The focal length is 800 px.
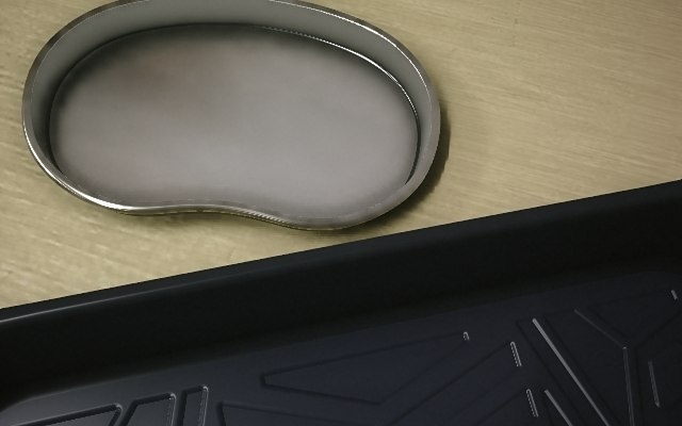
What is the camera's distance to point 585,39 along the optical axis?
0.440 meters

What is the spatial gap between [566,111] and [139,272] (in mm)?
232

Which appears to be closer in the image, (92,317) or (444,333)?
(92,317)

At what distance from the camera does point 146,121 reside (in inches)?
15.50

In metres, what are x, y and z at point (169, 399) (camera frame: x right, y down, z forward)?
(-0.072, 0.079, 0.337)

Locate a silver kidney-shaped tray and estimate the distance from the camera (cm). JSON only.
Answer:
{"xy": [95, 107], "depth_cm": 39.5}

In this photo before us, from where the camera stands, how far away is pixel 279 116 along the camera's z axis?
40.2 cm

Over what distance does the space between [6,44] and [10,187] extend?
0.273ft

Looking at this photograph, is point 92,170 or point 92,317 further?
point 92,170

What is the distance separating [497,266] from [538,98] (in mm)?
118

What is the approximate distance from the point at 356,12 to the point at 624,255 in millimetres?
190

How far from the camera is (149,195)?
1.237 ft

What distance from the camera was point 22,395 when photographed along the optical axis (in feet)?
1.084

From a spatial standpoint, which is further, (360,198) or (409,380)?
(360,198)

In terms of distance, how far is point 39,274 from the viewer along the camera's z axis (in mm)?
357

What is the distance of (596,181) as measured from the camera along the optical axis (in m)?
0.402

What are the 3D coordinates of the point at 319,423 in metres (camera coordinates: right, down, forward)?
(-0.009, 0.089, 0.338)

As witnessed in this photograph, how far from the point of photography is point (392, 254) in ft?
1.031
